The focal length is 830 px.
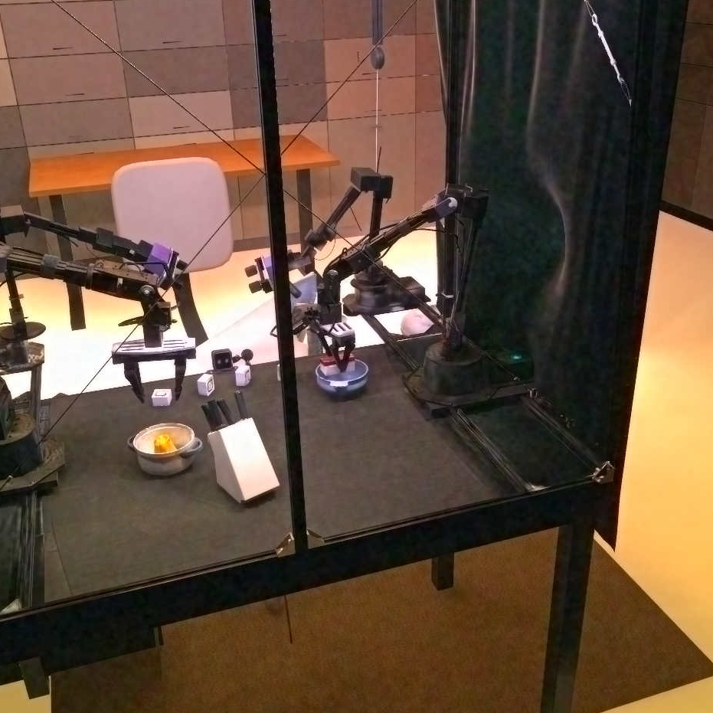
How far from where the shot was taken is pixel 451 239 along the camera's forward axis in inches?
81.47

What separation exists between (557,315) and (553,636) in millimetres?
673

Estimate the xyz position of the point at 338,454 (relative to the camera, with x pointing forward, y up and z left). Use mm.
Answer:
(1656, -197, 37)

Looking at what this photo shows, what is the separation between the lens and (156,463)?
1.58 metres

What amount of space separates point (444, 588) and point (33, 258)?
4.939 feet

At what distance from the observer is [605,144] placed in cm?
139.6

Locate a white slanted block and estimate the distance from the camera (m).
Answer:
(246, 469), 1.499 m

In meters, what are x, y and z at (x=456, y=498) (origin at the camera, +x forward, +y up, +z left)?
(1.509, -0.261, -0.184)

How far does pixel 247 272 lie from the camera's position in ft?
7.27

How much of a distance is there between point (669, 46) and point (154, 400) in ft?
4.07

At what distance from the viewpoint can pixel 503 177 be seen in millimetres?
1814

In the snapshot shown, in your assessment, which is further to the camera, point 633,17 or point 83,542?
point 83,542

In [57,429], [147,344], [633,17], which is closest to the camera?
[633,17]

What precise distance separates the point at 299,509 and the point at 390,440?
16.07 inches

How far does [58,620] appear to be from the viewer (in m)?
1.26

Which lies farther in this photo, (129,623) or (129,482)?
(129,482)

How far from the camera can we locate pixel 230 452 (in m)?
1.49

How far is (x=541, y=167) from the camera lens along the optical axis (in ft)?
5.43

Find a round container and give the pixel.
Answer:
(178, 457)
